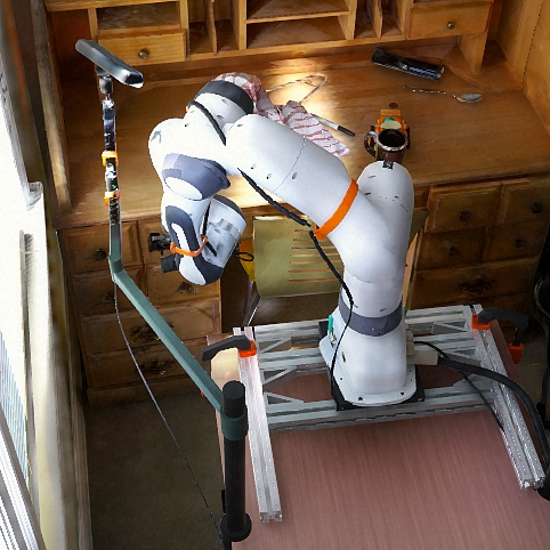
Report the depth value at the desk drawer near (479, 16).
Its depth is about 2.47 m.

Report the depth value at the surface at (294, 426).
Its depth is about 1.89 m.

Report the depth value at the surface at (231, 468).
Its depth is about 1.59 m.

